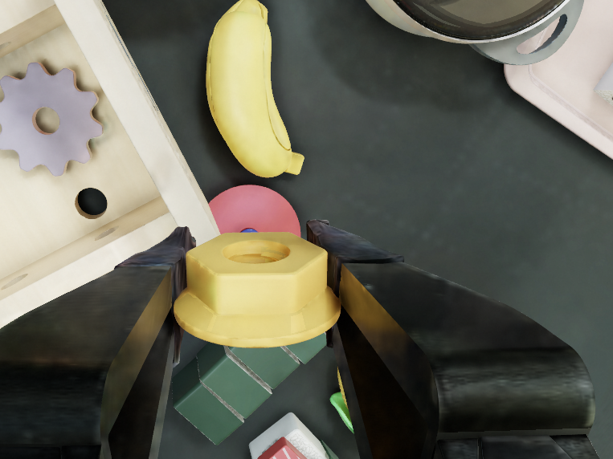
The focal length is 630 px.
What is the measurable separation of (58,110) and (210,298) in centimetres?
22.3

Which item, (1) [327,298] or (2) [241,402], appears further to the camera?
(2) [241,402]

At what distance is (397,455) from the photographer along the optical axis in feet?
0.371

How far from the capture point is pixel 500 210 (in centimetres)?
39.2

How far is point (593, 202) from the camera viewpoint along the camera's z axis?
405 millimetres

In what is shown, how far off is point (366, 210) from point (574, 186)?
0.127m

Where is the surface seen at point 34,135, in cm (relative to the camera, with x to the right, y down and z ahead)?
(-13.4, -4.6, 30.3)

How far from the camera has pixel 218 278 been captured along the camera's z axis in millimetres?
114

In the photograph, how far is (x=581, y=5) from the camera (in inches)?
12.74

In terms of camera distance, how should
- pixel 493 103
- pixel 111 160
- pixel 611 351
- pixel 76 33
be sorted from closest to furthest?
pixel 76 33
pixel 111 160
pixel 493 103
pixel 611 351

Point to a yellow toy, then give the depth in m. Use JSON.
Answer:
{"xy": [283, 296], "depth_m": 0.116}

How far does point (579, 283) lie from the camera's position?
1.364 feet

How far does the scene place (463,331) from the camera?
91 millimetres

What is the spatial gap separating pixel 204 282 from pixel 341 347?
0.033 metres

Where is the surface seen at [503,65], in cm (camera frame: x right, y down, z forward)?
(10.7, -8.9, 37.3)

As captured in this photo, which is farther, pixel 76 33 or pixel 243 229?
pixel 243 229

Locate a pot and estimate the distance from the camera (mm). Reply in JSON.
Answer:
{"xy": [503, 46], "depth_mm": 320}

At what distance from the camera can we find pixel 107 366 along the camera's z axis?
3.10 inches

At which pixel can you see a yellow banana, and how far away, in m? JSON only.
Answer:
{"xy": [250, 101], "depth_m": 0.311}
